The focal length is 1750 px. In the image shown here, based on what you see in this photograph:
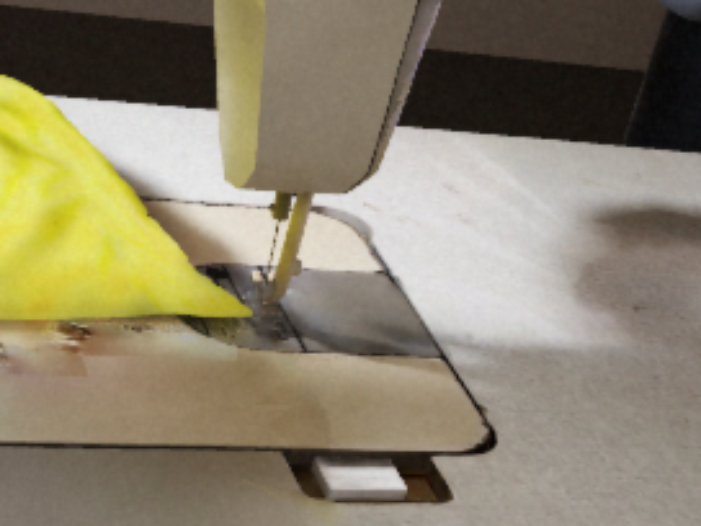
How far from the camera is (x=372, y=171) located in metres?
0.624

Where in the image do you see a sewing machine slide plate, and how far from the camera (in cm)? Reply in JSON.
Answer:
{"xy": [362, 326], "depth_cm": 68.8}

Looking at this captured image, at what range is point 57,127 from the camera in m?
0.764

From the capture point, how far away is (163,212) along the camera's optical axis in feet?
2.413

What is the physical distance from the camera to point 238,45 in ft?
2.012

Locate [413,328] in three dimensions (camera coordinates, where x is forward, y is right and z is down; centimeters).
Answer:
(69.6, 2.5, 2.6)

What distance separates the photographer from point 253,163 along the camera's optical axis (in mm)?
609

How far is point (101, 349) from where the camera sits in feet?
2.052

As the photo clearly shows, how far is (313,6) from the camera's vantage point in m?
0.577

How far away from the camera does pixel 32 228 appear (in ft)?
2.231
